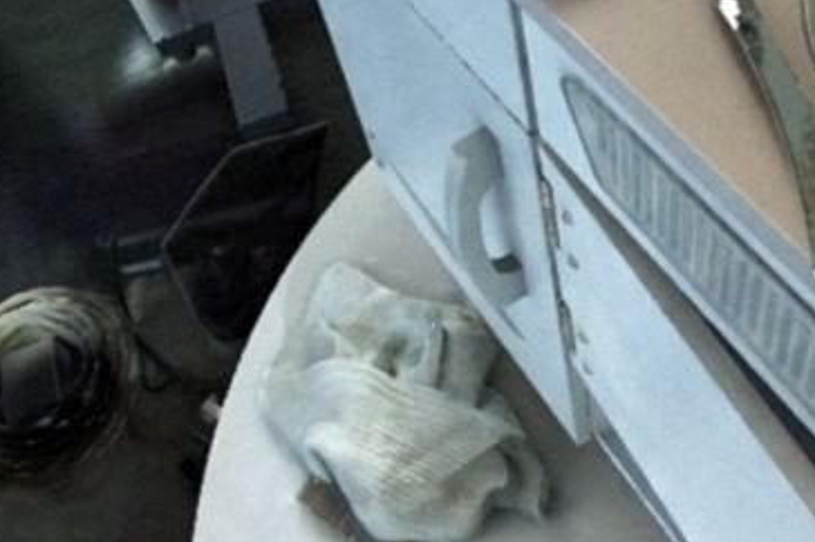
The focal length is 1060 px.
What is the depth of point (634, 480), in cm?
59.7
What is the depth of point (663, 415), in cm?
40.9
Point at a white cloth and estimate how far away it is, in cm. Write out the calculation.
Location: (336, 402)
Edges: (289, 453), (489, 373)
Size in pixels = sqrt((489 - 289)**2 + (453 - 373)**2) = 215 px
Actual size ~ 15.0 cm
Distance = focal length * actual size / size in pixels = 1060 * 15.0 / 215 = 74.0 cm
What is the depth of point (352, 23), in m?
0.591
